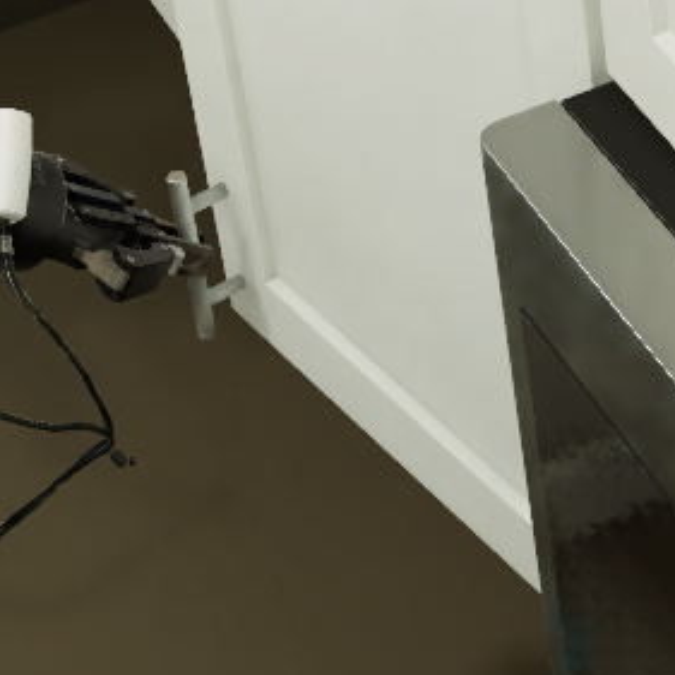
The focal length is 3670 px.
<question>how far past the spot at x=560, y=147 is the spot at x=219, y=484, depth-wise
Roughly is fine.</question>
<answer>1.2 m, approximately.</answer>
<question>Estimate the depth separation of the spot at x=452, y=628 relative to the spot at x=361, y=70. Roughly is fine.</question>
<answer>0.7 m farther.</answer>
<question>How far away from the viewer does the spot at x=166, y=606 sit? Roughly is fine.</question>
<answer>Approximately 2.8 m.</answer>
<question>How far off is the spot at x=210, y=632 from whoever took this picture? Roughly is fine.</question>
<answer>About 2.8 m from the camera.</answer>
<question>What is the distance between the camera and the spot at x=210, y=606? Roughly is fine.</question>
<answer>Roughly 2.8 m.</answer>
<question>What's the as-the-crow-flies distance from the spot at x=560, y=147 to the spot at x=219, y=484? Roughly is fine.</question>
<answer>The distance is about 1.2 m.</answer>
